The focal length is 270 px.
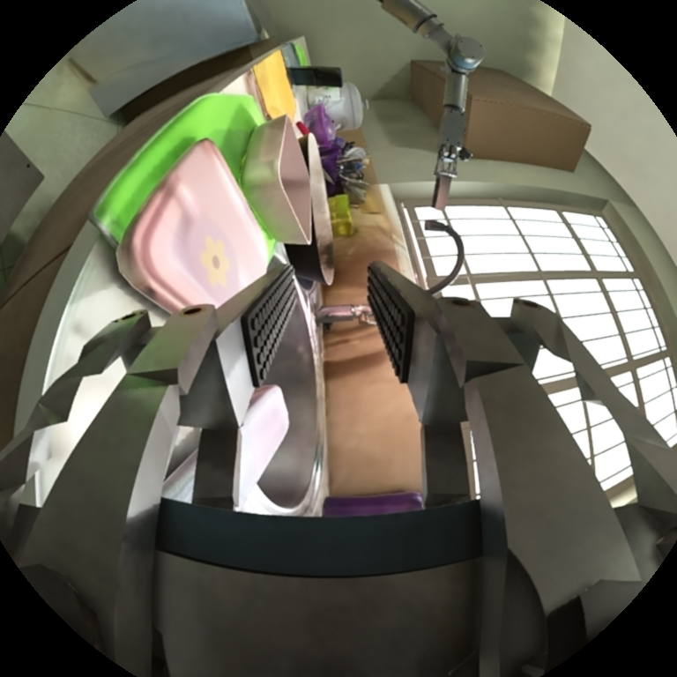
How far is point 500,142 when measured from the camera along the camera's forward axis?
2.718 ft

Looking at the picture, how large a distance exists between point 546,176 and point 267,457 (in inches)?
59.70

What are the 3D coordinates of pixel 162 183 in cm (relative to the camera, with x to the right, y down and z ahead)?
(-9.9, -8.7, 11.3)

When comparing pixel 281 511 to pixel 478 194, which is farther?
pixel 478 194

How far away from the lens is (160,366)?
1.15 inches

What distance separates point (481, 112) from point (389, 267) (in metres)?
1.206

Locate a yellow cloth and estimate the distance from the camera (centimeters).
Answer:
[276,85], 37.7 centimeters

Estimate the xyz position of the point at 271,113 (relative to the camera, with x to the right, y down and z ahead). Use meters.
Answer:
(-0.112, -0.379, 0.337)

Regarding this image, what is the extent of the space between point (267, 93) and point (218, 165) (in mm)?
327

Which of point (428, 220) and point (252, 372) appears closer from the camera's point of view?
point (252, 372)

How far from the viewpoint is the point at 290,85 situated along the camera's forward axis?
1.618 ft

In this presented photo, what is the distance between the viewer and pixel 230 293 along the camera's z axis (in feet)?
0.620

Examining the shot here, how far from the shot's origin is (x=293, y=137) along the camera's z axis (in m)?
0.292

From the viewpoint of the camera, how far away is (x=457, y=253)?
1.817ft

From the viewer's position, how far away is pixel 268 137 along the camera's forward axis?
0.236m

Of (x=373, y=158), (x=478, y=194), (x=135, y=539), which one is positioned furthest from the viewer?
(x=373, y=158)

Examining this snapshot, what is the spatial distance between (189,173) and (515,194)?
49.99 inches

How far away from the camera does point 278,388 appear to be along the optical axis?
245 mm
